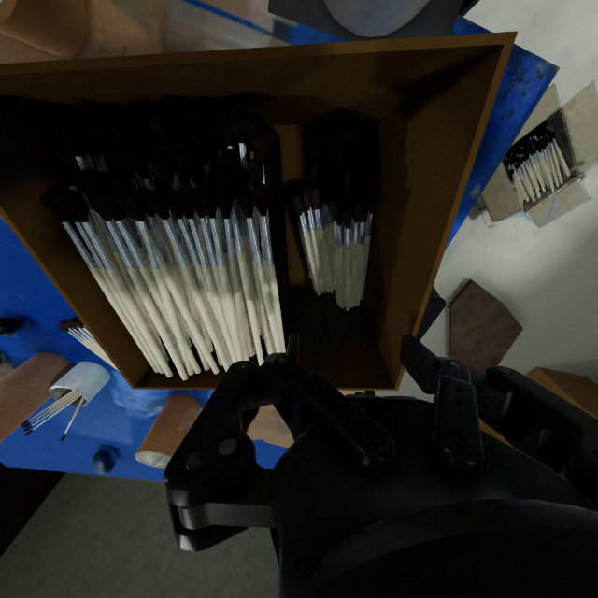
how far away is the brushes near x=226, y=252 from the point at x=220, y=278 2.3 centimetres
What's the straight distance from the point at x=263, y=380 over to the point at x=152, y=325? 18.6 centimetres
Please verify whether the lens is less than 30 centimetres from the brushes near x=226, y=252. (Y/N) Y
